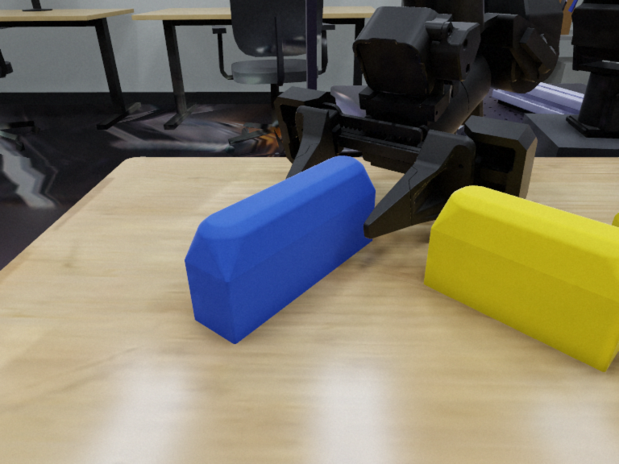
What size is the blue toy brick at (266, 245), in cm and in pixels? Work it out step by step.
Physical span ≈ 12.8 cm
Endpoints: (191, 303), (366, 170)
Apparent span = √((366 - 191)² + (303 - 170)²) = 220 px
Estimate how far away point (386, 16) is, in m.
0.282
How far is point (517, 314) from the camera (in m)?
0.226
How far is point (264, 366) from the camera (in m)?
0.210
